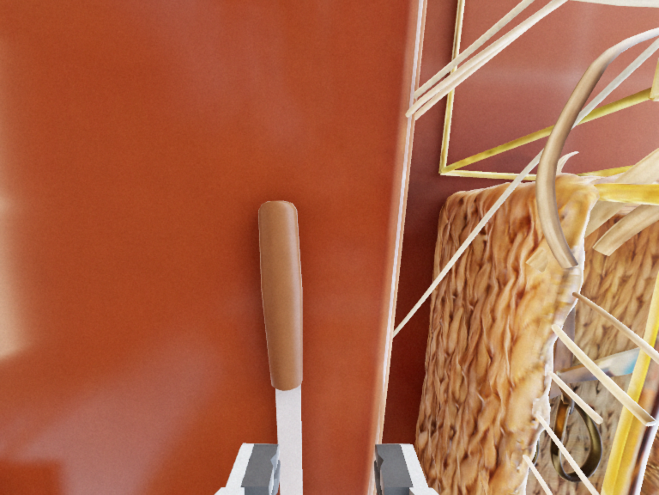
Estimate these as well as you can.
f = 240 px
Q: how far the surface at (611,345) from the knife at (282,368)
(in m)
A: 0.353m
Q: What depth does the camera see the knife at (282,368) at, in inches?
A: 4.4in
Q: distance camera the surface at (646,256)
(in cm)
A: 24.1cm
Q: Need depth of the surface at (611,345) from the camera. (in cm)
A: 25.7cm
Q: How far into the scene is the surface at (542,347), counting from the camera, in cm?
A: 12.3cm
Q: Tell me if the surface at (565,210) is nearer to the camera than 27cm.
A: yes
